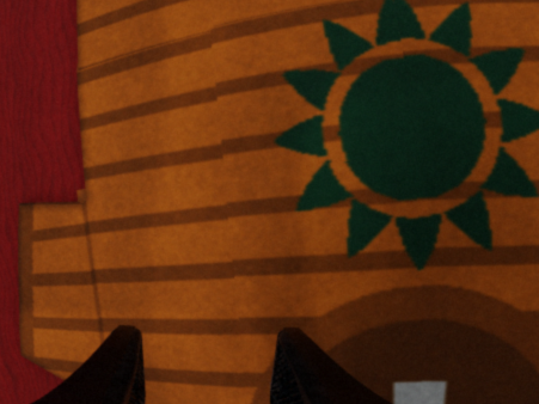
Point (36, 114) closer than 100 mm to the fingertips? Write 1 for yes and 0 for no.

0

